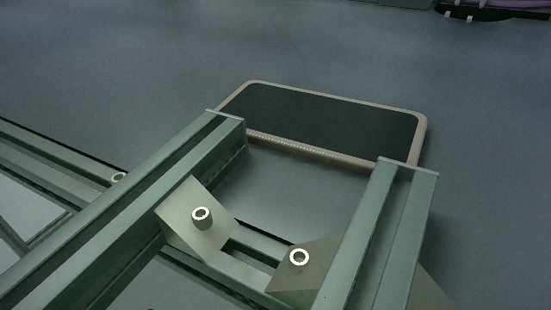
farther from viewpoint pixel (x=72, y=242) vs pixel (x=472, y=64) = pixel (x=472, y=64)
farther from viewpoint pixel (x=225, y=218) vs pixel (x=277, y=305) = pixel (x=225, y=218)
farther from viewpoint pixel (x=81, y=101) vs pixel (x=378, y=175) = pixel (x=81, y=101)
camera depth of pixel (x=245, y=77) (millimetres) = 309
